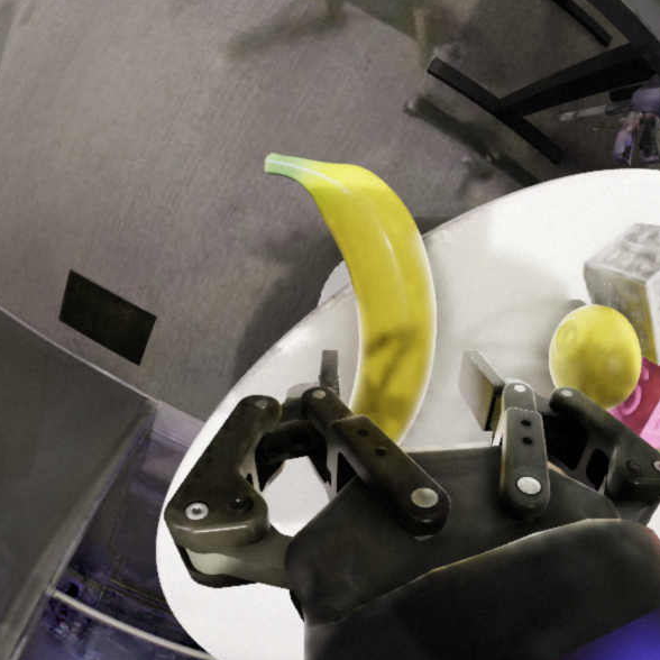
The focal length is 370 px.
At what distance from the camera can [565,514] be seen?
2.65 inches

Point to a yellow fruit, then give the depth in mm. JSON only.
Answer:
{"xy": [581, 338], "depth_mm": 154}

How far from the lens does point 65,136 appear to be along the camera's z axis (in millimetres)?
1029

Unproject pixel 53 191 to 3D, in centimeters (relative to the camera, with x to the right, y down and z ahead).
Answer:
(-109.1, -54.5, 109.9)

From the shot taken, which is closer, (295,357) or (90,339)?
(295,357)

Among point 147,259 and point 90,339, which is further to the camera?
point 90,339

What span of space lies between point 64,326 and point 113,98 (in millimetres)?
937

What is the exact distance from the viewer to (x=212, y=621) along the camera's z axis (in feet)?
0.97

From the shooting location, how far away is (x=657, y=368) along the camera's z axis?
162mm

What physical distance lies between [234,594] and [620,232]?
417 mm

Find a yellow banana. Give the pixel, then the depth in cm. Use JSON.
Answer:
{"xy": [399, 365], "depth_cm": 15.2}

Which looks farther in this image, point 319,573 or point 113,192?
point 113,192

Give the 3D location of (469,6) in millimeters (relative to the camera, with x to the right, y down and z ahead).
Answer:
(502, -1175, 905)

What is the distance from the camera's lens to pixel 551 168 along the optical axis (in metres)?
1.12

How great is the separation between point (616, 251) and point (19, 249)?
182.5cm

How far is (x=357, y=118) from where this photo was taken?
1070 millimetres

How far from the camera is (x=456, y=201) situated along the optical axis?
1.17 meters

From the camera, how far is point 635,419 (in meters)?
0.17

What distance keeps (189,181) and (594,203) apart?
1.23 meters
